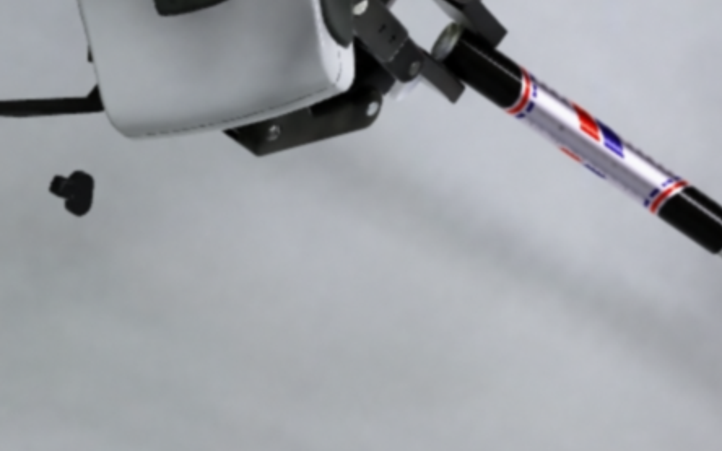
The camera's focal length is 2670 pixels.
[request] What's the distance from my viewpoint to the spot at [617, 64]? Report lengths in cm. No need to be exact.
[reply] 103 centimeters
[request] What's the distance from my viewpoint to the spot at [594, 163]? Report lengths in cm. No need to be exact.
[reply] 88 centimeters
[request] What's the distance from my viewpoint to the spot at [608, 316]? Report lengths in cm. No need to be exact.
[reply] 102 centimeters
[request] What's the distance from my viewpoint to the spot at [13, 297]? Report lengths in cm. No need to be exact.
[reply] 103 centimeters
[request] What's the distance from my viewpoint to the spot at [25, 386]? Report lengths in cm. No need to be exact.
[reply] 102 centimeters
